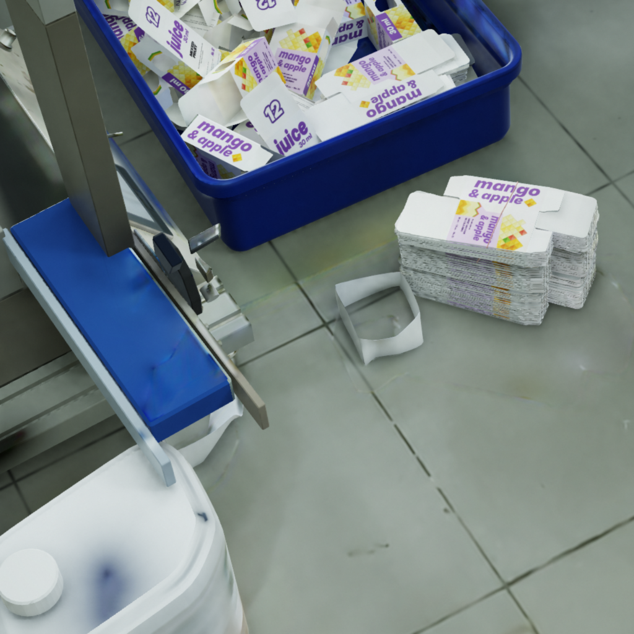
Camera-to-blue plastic bin at column 480, row 111 range (feet)? Round it. approximately 7 ft
How far does the blue plastic bin at column 480, row 111 sit from the white paper band at column 364, row 350 (feet)? Round it. approximately 1 ft
What's the depth of the white paper band at column 364, row 350 in this frame (feet)? Round it. approximately 6 ft
Compare the spot at pixel column 538, row 2 with the spot at pixel column 363, row 381: which one is closer to the camera? the spot at pixel column 363, row 381
